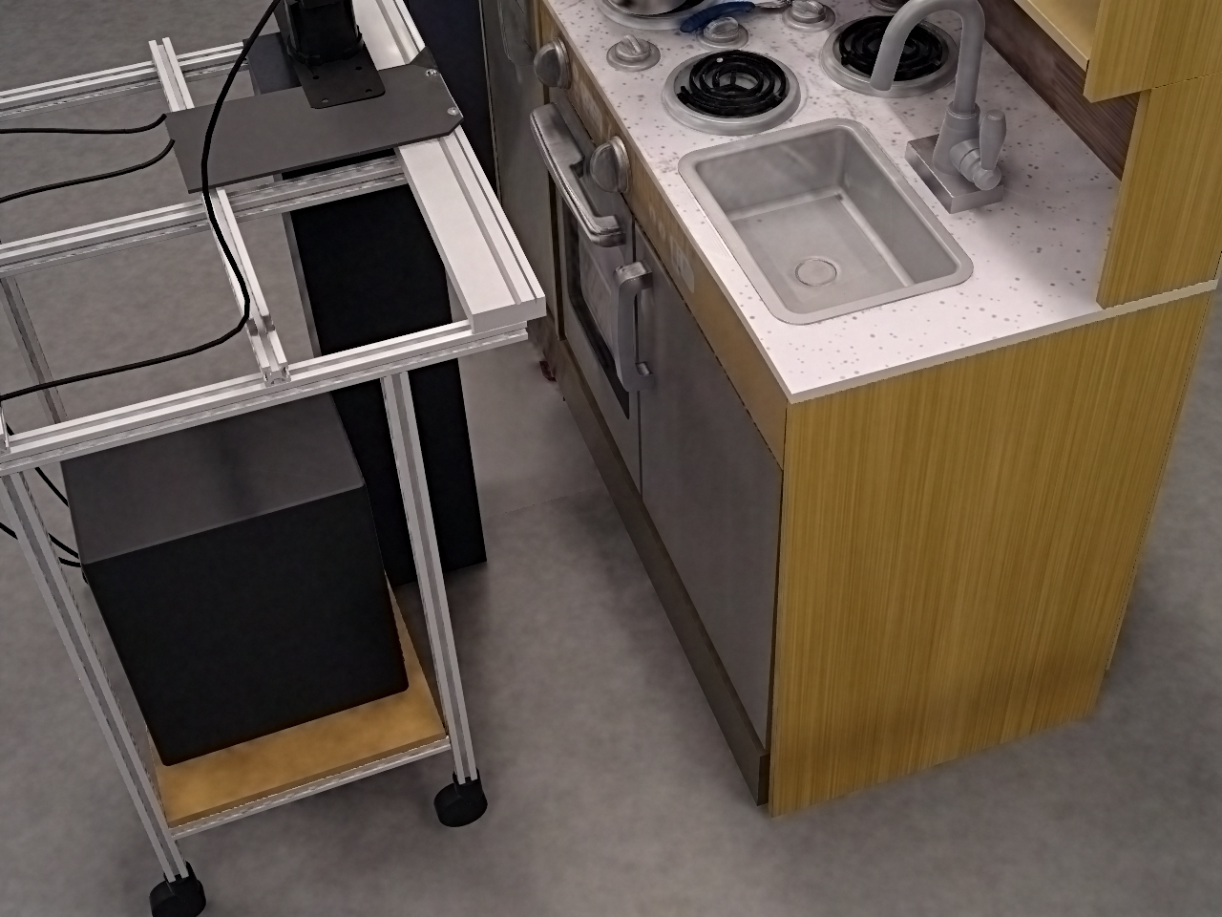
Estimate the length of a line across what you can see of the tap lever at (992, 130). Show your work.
Real span: about 5.5 cm
Opposite edges: (992, 108), (992, 169)
Apparent span = 169 - 108 = 61 px
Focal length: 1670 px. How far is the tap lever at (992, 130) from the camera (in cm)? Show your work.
Depth = focal length * real span / apparent span = 1670 * 5.5 / 61 = 150.6 cm
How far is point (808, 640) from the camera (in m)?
1.561
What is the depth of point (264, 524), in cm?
145.5
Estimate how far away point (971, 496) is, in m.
1.492
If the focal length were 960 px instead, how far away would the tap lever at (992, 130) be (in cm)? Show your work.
Depth = focal length * real span / apparent span = 960 * 5.5 / 61 = 86.6 cm
